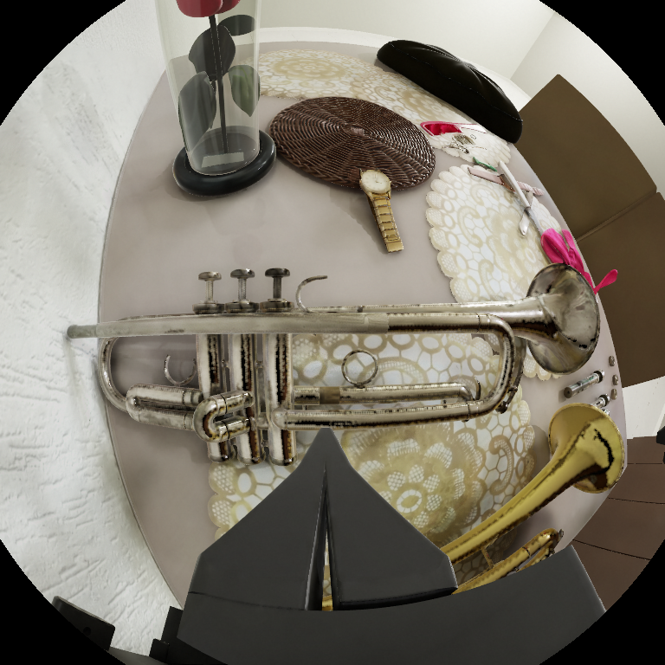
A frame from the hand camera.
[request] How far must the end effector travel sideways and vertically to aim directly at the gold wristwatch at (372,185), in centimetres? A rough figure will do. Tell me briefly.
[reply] Roughly 5 cm to the right and 13 cm up.
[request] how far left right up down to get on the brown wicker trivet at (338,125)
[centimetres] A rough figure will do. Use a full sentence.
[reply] The offset is 2 cm to the right and 25 cm up.
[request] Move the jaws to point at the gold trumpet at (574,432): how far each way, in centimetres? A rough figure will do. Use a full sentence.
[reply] The offset is 26 cm to the right and 9 cm down.
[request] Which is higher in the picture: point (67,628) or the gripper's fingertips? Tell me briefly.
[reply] In the picture, the gripper's fingertips appear higher than point (67,628).
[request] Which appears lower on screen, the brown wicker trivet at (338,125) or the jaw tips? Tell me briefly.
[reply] The jaw tips are lower in the image.
